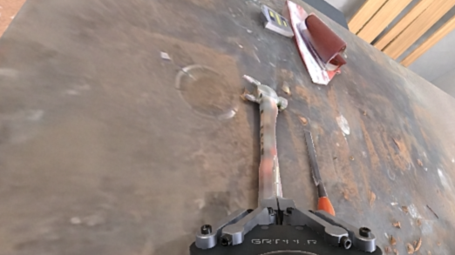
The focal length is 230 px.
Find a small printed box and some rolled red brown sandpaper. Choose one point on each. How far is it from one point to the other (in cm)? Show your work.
Small printed box: at (268, 15), depth ≈ 49.7 cm
Rolled red brown sandpaper: at (333, 51), depth ≈ 51.7 cm
Gap in the image plane ≈ 16.2 cm
Depth gap = 51.7 - 49.7 = 2.0 cm
Total distance = sqrt(gap in the image plane^2 + depth gap^2) = sqrt(16.2^2 + 2.0^2) = 16.3 cm
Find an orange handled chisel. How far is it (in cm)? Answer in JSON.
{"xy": [315, 170], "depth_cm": 38.7}
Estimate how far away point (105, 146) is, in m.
0.24
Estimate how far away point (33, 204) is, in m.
0.20
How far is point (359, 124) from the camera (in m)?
0.55
